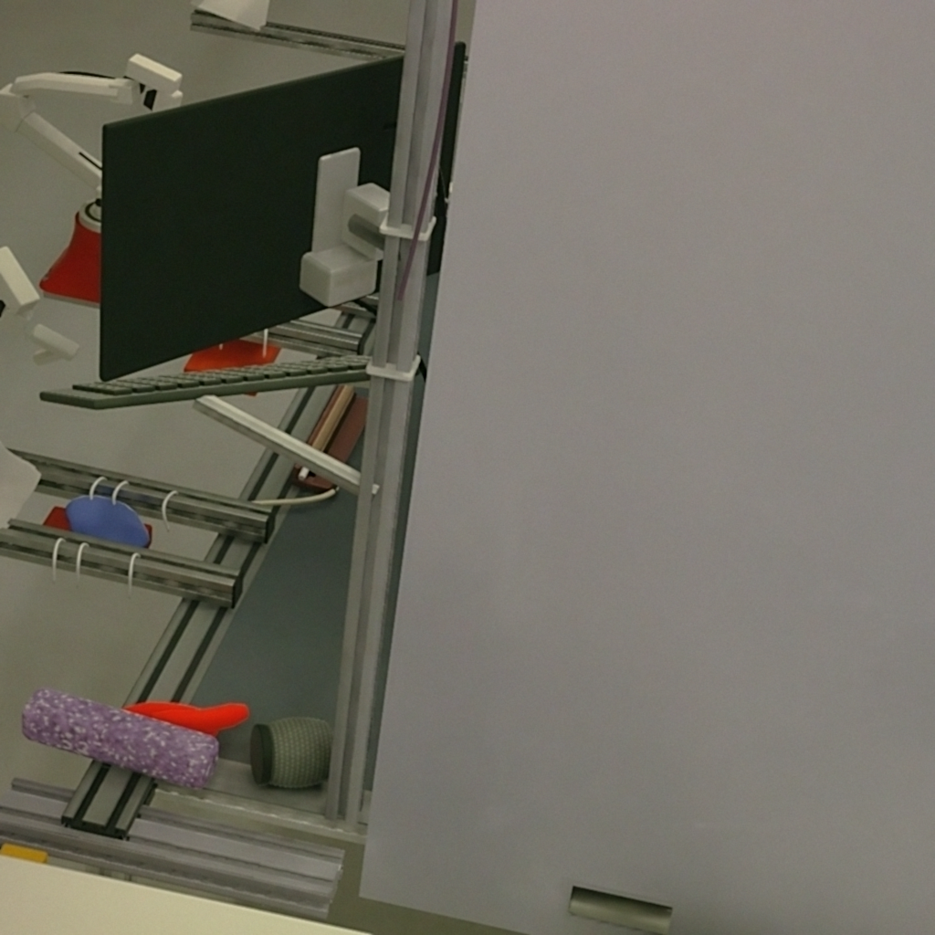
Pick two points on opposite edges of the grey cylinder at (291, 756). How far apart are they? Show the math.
Real size: about 6.2 cm
Endpoints: (291, 717), (291, 786)
Size in the image = 786 - 717 = 69 px
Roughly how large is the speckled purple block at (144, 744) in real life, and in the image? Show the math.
Real size: about 18.6 cm
Endpoints: (22, 709), (217, 766)
Size in the image = sqrt((217 - 22)^2 + (766 - 709)^2) = 203 px
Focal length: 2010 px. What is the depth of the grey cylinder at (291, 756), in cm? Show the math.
Depth = focal length * real size / size in the image = 2010 * 6.2 / 69 = 180.6 cm
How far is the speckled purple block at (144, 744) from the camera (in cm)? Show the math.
Depth = focal length * real size / size in the image = 2010 * 18.6 / 203 = 184.2 cm
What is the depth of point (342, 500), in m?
2.229
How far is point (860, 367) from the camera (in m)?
1.453
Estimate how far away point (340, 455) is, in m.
2.289
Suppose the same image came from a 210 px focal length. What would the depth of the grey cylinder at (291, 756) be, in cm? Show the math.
Depth = focal length * real size / size in the image = 210 * 6.2 / 69 = 18.9 cm
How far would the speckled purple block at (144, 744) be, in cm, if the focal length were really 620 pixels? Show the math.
Depth = focal length * real size / size in the image = 620 * 18.6 / 203 = 56.8 cm
